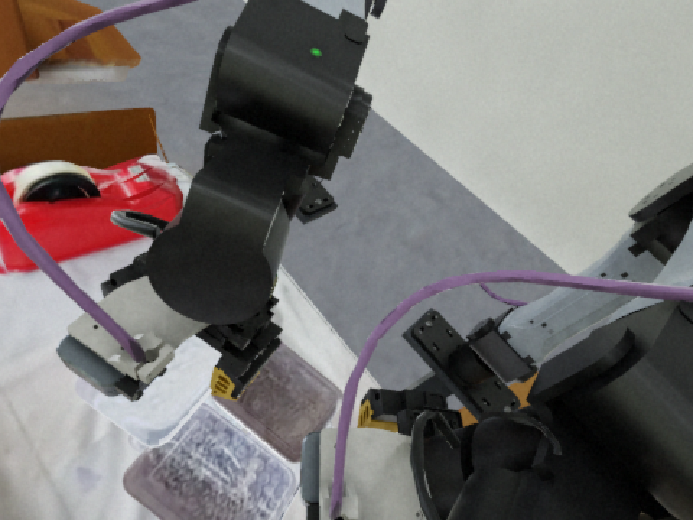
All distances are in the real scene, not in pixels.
Q1. Judging from the image, how far is the spot at column 211, row 468 from the spot at column 670, row 324?
A1. About 14.7 inches

Q2. What depth does the camera see the spot at column 670, row 324 at?
A2. About 6.4 inches

Q3. Camera-to-spot at column 211, row 468 range?
A3. About 14.6 inches

Q4. Looking at this photo, what's the depth of the spot at column 288, row 123?
A4. About 8.7 inches

Q5. Tell me the distance from the camera to the spot at column 224, row 308.
A5. About 7.7 inches

Q6. Looking at this photo, is the spot at column 70, row 211 or the spot at column 199, row 267 farther from where the picture was taken?
A6. The spot at column 70, row 211

